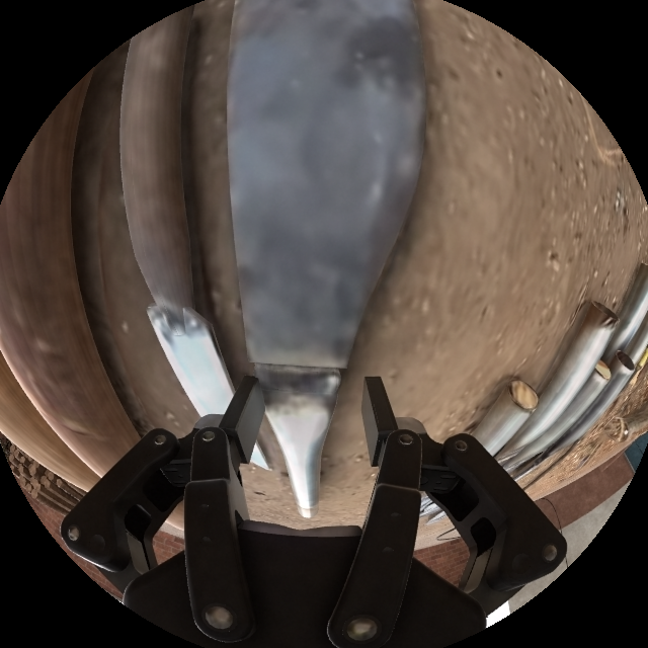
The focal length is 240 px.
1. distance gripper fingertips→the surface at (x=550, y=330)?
17.6 cm
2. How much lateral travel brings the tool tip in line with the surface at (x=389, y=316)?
right by 3.7 cm
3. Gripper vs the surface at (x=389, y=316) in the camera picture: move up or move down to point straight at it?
up
